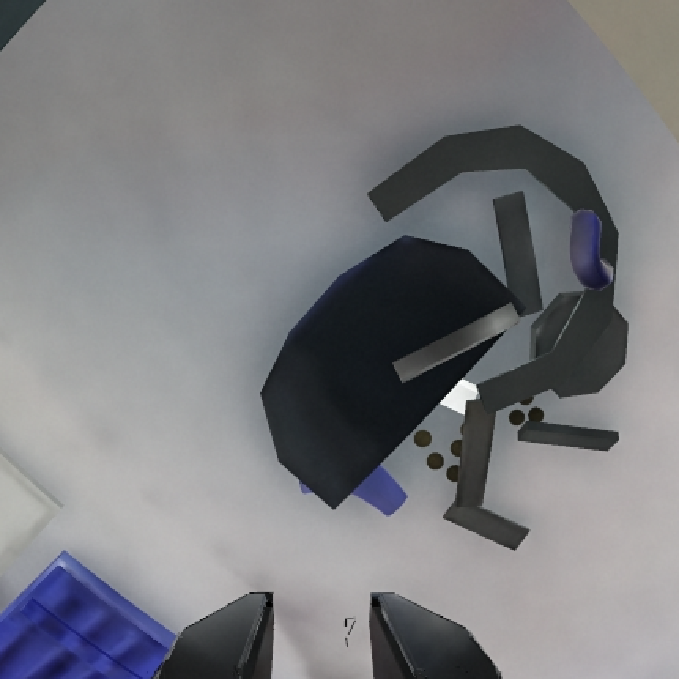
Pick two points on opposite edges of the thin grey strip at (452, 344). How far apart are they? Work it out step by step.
True span ~ 2.3 cm
Opposite edges: (397, 373), (516, 312)
Span in the image = sqrt((516 - 397)**2 + (373 - 312)**2) = 134 px
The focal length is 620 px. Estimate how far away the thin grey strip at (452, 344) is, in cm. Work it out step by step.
Distance = focal length * true span / span in the image = 620 * 2.3 / 134 = 10.6 cm
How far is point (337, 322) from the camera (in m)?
0.109
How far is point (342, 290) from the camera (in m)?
0.109
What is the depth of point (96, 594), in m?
0.130
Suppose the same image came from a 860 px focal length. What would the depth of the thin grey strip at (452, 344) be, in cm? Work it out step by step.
Distance = focal length * true span / span in the image = 860 * 2.3 / 134 = 14.8 cm
